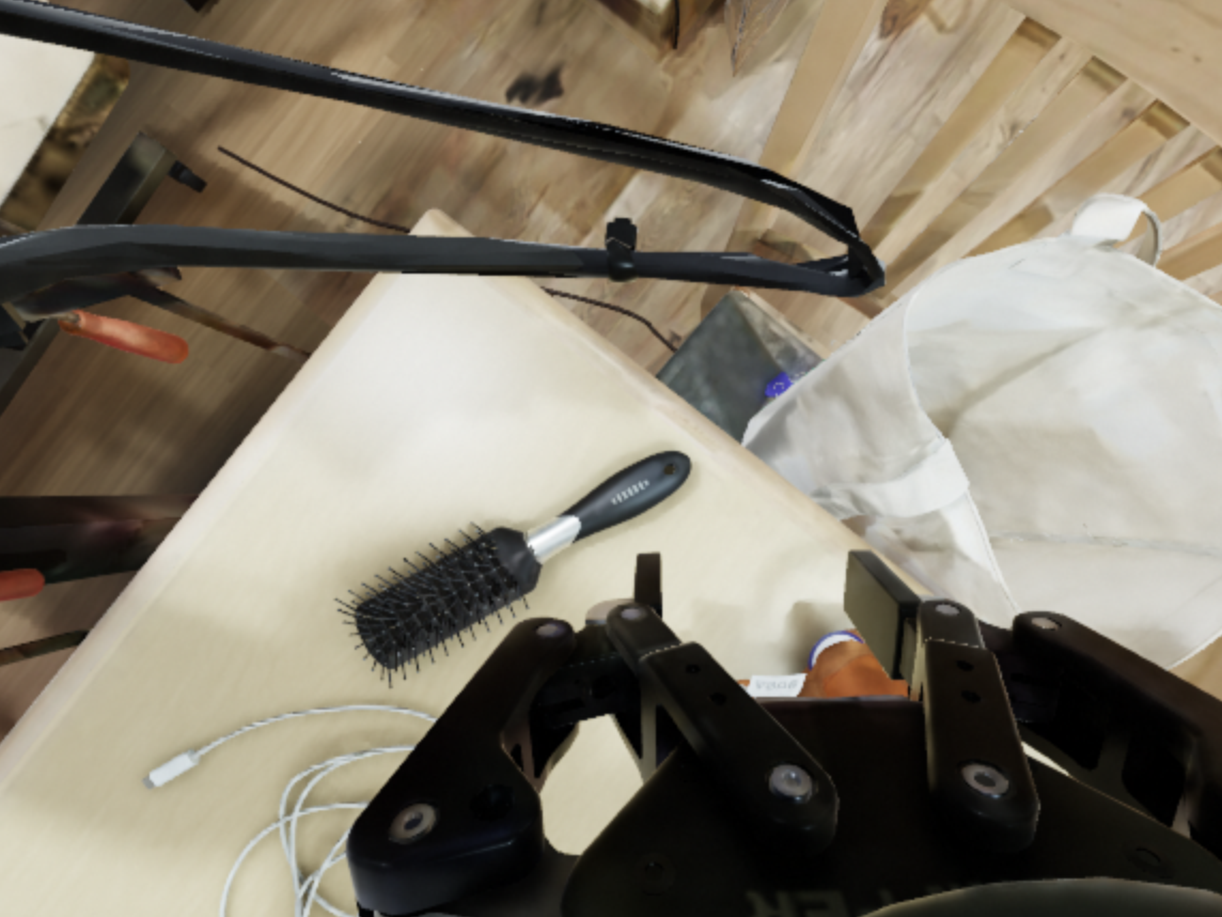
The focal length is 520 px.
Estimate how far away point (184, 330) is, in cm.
108.1
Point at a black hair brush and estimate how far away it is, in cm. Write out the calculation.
Location: (434, 605)
Opposite edges: (354, 648), (688, 457)
Apparent size = sqrt((688 - 354)**2 + (648 - 457)**2) = 385 px
Real size ~ 22.2 cm
Distance from the camera = focal length * real size / apparent size = 520 * 22.2 / 385 = 30.0 cm
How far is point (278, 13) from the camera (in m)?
1.091
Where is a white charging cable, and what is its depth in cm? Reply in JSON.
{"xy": [163, 774], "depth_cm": 31.7}
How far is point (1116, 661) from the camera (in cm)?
9.9
